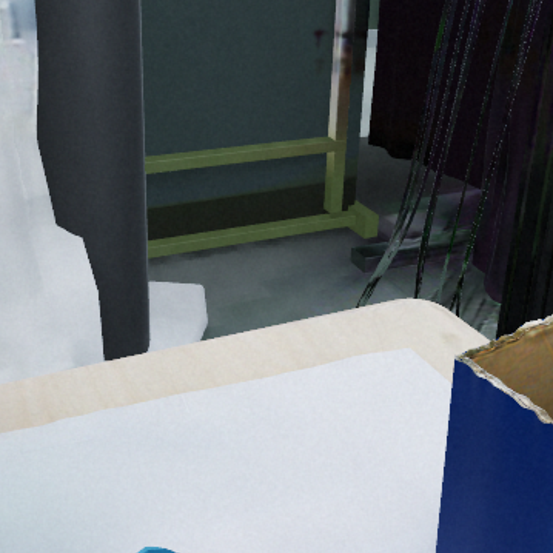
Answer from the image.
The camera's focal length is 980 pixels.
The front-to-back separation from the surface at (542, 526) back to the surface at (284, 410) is 27.6 cm.
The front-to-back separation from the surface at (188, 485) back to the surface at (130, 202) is 116.9 cm.
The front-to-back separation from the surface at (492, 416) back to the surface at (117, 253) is 137.5 cm.
